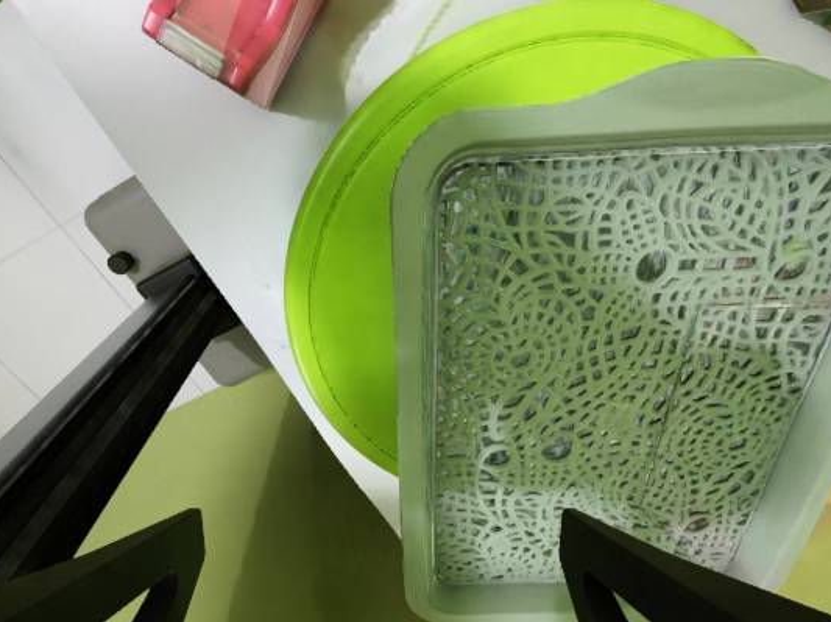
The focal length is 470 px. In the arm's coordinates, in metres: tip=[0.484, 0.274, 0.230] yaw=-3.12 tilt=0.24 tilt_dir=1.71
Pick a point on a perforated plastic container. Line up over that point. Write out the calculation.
Perforated plastic container: at (794, 485)
Spot straight below the gripper: (379, 278)
Offset right in the image ≈ 0.183 m
Offset up in the image ≈ -0.059 m
Image right, in the arm's axes = (cos(yaw), sin(yaw)) = (cos(-3.12), sin(-3.12)) = (-1.000, -0.022)
Image up, in the arm's axes = (-sin(yaw), cos(yaw)) = (0.022, -1.000)
Move = offset right · image right + offset up · image up = 0.183 · (-1.000, -0.022) + (-0.059) · (0.022, -1.000) = (-0.184, 0.055) m
New position = tip + move = (0.484, 0.274) + (-0.184, 0.055) = (0.300, 0.329) m
Length of the move = √((-0.184)² + 0.055²) = 0.192 m
Lined up before the move (within 0.02 m)? 0.192 ≥ 0.02, so no
